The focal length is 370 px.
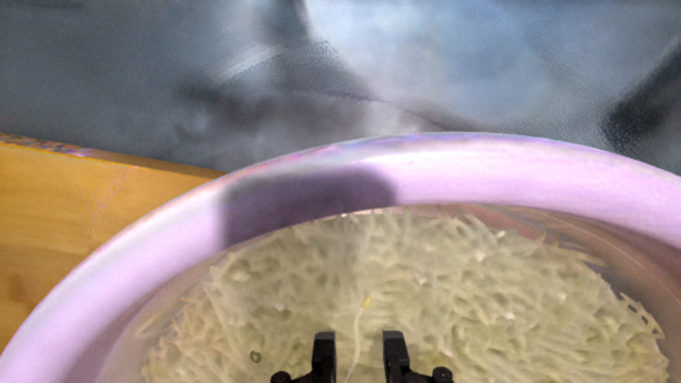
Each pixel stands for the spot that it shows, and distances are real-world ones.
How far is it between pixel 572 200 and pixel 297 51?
17.2cm

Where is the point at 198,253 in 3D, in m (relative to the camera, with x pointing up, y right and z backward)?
(-0.017, -0.039, -0.104)

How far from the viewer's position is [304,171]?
9.7cm

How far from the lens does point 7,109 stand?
23.0 centimetres

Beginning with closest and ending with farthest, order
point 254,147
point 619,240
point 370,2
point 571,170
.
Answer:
point 571,170 → point 619,240 → point 370,2 → point 254,147

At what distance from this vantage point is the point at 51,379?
0.118 m

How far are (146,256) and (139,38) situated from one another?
0.557 ft

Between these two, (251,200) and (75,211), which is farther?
(75,211)

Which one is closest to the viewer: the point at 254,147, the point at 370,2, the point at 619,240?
the point at 619,240

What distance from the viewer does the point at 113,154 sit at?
232 mm

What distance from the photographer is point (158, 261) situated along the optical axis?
0.104m

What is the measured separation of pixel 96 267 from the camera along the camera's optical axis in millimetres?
105

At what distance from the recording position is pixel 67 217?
0.227 m

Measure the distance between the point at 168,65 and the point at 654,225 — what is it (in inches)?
9.41

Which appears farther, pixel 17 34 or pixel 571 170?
pixel 17 34

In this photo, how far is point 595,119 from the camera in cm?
23.2

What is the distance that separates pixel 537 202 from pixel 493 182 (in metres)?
0.014

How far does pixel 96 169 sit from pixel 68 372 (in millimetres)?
130

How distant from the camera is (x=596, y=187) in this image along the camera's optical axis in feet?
0.322

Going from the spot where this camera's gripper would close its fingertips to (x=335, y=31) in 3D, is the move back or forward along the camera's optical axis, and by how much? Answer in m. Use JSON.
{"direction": "forward", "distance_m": 0.048}

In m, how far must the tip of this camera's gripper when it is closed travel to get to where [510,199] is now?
0.102

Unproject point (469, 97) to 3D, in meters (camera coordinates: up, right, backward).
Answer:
(0.058, 0.079, -0.228)

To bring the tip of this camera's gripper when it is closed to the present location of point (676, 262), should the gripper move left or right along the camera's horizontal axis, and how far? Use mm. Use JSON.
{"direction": "right", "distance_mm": 102}

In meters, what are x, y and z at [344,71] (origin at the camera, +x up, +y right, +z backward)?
(0.072, 0.002, -0.224)

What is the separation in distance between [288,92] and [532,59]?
147mm

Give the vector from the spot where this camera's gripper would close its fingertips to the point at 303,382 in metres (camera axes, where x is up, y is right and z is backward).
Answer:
(-0.003, -0.022, 0.033)

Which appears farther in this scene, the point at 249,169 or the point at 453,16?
the point at 453,16
